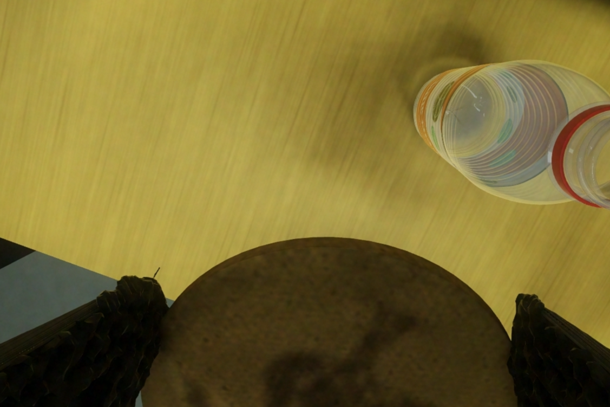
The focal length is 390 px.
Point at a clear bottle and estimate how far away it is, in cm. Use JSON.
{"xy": [517, 114], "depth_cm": 13.8}
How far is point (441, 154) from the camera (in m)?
0.231
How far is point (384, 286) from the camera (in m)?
0.090
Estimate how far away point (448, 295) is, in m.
0.091
